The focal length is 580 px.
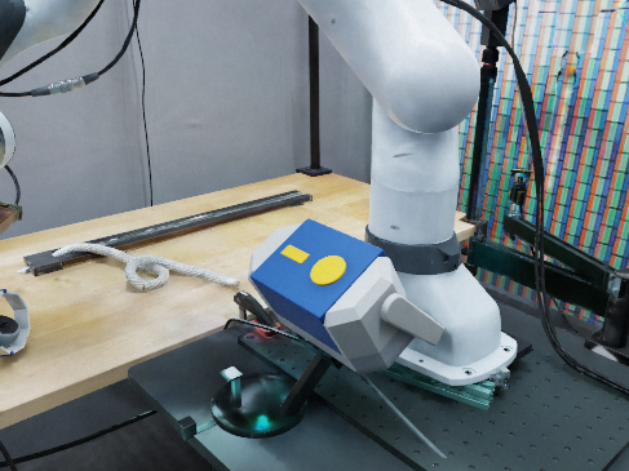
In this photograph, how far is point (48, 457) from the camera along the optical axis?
1631mm

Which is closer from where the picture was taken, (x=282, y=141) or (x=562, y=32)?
(x=562, y=32)

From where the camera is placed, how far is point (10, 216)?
2.605 ft

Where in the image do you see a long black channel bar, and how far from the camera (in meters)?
(114, 240), 1.172 meters

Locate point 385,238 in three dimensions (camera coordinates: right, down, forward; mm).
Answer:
(88, 3, 718)

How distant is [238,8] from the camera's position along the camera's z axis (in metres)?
1.562

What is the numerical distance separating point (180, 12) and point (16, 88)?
1.453ft

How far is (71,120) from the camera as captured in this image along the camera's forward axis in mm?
1389

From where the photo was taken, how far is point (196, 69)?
1.542 m

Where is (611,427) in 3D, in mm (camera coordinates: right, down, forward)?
(335, 217, 650)

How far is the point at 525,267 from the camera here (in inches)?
35.40

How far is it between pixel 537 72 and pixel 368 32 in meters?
1.007

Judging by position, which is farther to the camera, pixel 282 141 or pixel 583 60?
pixel 282 141

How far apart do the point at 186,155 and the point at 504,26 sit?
2.895 feet

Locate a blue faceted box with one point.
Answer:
(302,290)

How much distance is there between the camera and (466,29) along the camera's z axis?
5.172ft

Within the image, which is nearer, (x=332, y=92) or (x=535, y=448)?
(x=535, y=448)

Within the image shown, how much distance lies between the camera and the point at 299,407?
2.187ft

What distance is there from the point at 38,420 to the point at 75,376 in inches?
37.99
